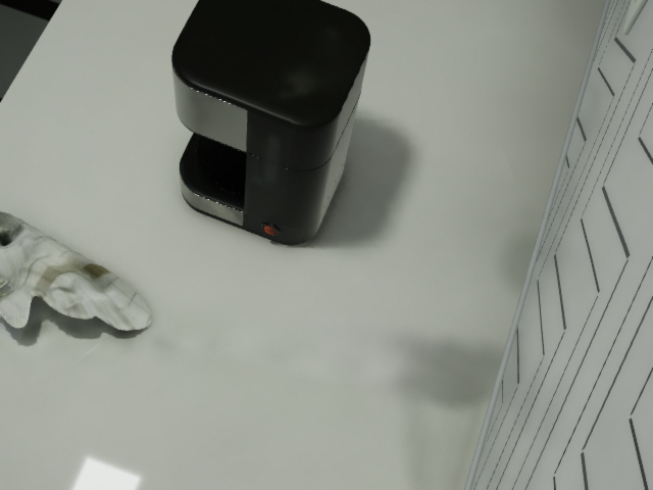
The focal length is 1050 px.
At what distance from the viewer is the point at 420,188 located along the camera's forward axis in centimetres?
122.0

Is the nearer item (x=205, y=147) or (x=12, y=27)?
(x=205, y=147)

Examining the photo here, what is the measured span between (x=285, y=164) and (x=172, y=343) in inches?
9.43

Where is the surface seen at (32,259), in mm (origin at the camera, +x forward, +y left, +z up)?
(1081, 303, -15)

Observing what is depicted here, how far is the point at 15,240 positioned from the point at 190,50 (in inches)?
11.40

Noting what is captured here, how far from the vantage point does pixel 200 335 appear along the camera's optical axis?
3.663 feet

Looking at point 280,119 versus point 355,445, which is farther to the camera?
point 355,445

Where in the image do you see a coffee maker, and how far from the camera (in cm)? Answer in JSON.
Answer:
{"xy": [235, 72], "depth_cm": 96.0}

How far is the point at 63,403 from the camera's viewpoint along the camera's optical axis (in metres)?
1.071

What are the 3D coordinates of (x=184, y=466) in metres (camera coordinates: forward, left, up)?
(1.056, 0.143, -0.222)

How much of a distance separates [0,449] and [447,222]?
541 millimetres

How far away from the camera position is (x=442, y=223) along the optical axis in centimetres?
120.3

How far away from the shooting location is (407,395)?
1111 millimetres

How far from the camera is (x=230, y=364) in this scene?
1.106 m

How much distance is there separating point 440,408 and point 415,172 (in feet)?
0.936

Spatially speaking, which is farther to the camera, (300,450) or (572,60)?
(572,60)

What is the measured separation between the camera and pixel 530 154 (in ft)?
4.116

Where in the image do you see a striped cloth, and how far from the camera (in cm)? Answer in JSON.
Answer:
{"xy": [46, 263], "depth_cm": 107.7}

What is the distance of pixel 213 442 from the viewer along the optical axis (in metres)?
1.069
